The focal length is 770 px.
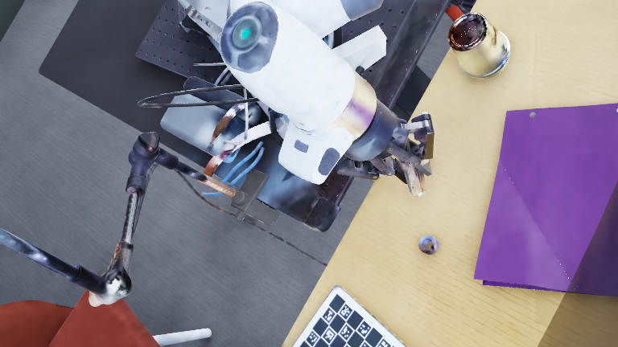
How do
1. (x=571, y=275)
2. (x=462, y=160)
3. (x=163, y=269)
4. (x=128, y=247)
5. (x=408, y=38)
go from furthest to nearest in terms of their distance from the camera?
1. (x=163, y=269)
2. (x=408, y=38)
3. (x=462, y=160)
4. (x=128, y=247)
5. (x=571, y=275)

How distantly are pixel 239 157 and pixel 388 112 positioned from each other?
0.456 metres

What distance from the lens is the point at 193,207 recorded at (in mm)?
2424

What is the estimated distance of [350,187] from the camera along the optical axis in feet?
6.830

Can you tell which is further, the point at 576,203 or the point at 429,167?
the point at 429,167

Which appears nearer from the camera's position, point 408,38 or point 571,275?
point 571,275

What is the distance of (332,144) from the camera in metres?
0.821

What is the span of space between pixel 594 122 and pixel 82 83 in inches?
44.36

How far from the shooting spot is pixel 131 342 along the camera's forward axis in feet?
5.577

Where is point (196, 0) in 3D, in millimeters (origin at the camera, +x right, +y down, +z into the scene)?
(-183, -282, 1250)

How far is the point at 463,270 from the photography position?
968mm

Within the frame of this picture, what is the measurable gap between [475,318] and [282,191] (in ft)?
1.268

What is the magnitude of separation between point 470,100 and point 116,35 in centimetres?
90.1

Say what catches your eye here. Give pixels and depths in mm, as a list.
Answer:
- metal cup (479,58): 1011 mm

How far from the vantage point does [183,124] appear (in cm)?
128.3

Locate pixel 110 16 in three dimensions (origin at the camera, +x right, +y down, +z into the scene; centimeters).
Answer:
(-44.0, -34.9, 170.7)

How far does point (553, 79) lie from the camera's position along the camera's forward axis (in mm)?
994

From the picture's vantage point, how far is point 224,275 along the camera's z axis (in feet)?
7.340
